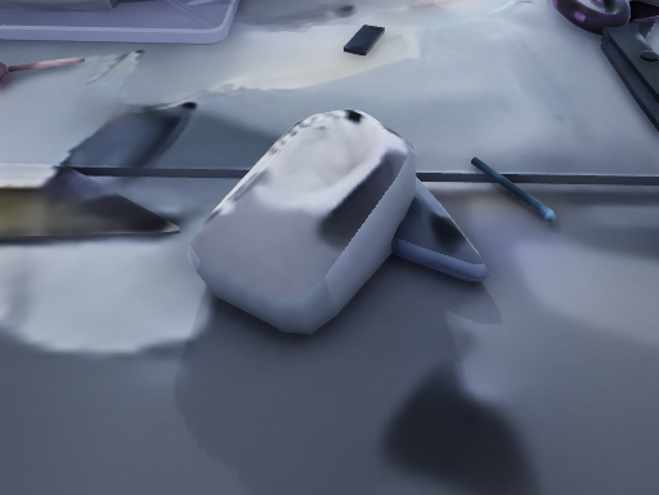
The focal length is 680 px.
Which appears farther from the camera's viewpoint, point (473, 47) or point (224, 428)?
point (473, 47)

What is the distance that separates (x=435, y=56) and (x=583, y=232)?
0.193 m

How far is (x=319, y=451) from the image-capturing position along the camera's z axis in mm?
255

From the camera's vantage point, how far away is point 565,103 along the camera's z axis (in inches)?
16.95

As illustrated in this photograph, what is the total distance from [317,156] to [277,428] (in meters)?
0.117

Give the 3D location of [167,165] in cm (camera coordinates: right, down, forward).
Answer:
(-9.1, -4.6, 38.6)

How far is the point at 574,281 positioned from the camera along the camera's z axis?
31.8 centimetres

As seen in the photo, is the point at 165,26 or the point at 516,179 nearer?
the point at 516,179

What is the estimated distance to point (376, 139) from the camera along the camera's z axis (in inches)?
12.08

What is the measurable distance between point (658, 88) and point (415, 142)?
0.530ft

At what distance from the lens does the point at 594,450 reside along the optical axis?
254 millimetres

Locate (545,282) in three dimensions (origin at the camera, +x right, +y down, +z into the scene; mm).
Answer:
(100, 16, 317)

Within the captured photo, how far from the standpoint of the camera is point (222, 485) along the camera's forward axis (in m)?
0.245

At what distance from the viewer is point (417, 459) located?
0.827ft

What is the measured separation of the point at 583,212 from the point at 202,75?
26.1 centimetres

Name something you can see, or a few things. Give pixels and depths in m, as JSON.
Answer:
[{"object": "small dark rectangular block", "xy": [362, 48], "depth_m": 0.480}, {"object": "thin dark blue rod", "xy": [550, 212], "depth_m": 0.347}, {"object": "rounded grey block", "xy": [330, 205], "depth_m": 0.289}, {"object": "screwdriver", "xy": [61, 62], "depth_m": 0.467}]

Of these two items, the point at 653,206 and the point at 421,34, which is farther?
the point at 421,34

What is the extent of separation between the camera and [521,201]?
0.361 metres
